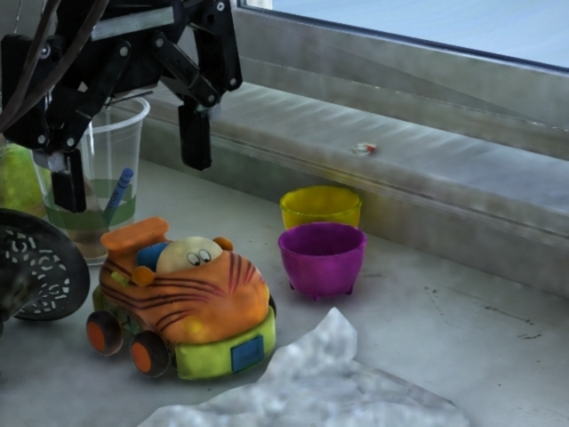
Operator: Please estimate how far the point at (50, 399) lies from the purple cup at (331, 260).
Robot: 0.201 m
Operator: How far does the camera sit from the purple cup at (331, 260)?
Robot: 0.819 m
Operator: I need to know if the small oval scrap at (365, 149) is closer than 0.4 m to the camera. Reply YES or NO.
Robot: NO
